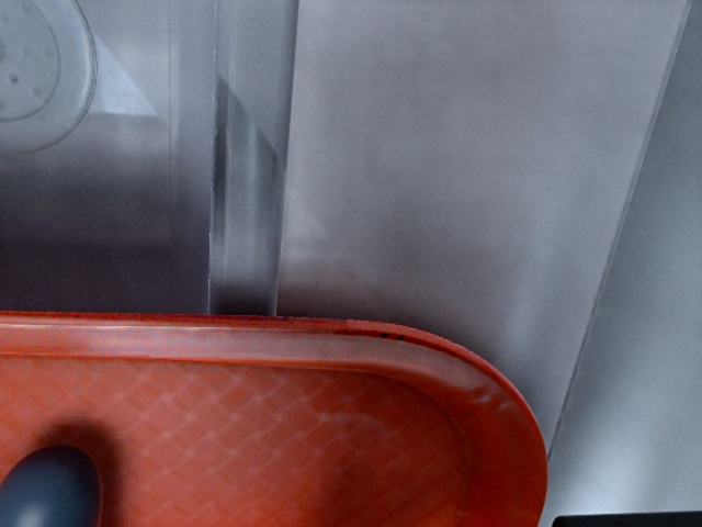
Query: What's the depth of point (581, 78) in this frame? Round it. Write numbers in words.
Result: thirteen centimetres
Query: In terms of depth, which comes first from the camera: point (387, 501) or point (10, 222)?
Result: point (387, 501)
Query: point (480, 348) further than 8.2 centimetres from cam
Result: yes
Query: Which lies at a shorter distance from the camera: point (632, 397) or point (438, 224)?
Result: point (438, 224)
